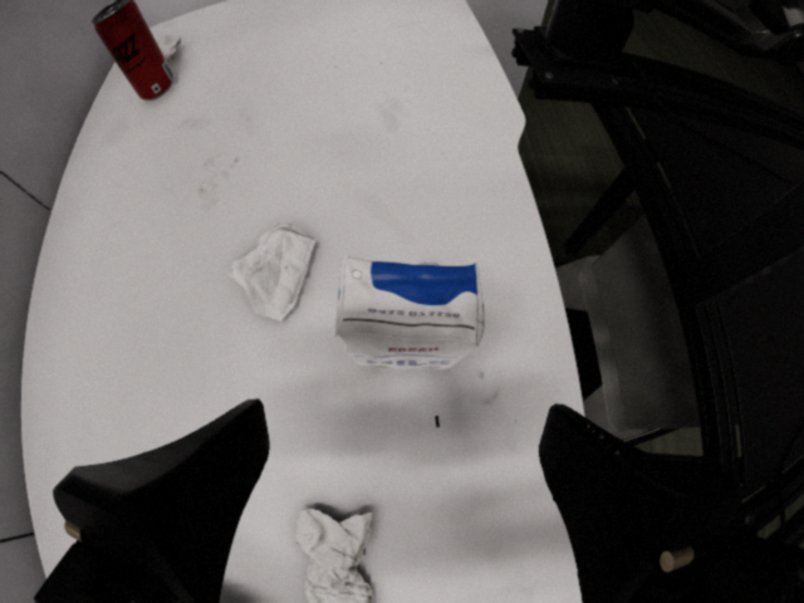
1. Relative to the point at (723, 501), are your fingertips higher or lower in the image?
In the image, the fingertips appear higher than the point at (723, 501).
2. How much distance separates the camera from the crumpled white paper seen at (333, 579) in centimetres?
I'd say 20 cm.
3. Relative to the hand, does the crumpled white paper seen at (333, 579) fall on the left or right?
Looks like left.
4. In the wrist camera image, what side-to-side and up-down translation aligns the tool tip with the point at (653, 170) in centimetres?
30 cm to the right and 13 cm up in the end effector's frame.
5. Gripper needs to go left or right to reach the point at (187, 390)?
That's left.
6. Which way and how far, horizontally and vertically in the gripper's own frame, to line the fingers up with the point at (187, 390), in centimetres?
The alignment correction needed for the point at (187, 390) in gripper coordinates is 17 cm to the left and 7 cm down.
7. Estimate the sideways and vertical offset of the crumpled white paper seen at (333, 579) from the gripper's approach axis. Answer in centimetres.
To line the gripper up with the crumpled white paper seen at (333, 579) in its own frame, it should move 5 cm to the left and 17 cm down.
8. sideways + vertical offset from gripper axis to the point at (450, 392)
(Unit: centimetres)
In gripper coordinates, pointing the fingers straight at the point at (450, 392) calls for a shift of 3 cm to the right and 6 cm down.
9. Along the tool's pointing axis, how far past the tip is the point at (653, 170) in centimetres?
The point at (653, 170): 28 cm.
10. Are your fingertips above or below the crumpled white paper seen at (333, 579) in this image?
The fingertips appear above the crumpled white paper seen at (333, 579) in the image.
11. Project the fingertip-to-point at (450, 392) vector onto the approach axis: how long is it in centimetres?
I'd say 13 cm.
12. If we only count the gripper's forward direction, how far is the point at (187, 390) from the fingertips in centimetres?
12 cm ahead.
